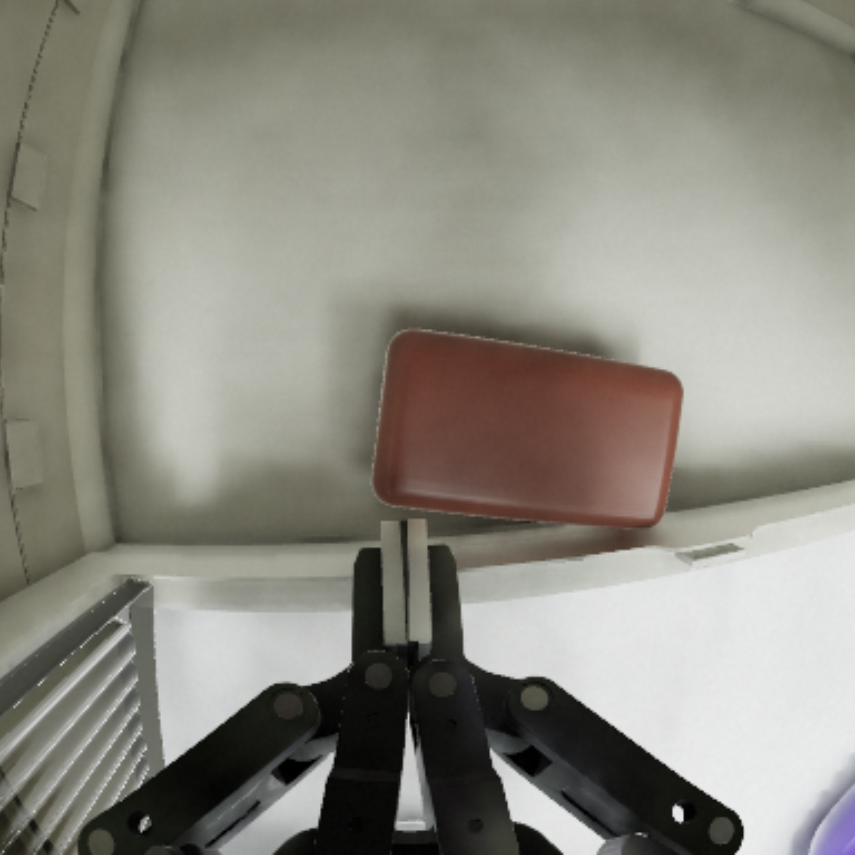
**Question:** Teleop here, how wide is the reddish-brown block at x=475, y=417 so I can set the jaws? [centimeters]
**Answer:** The reddish-brown block at x=475, y=417 is roughly 5.3 centimetres across.

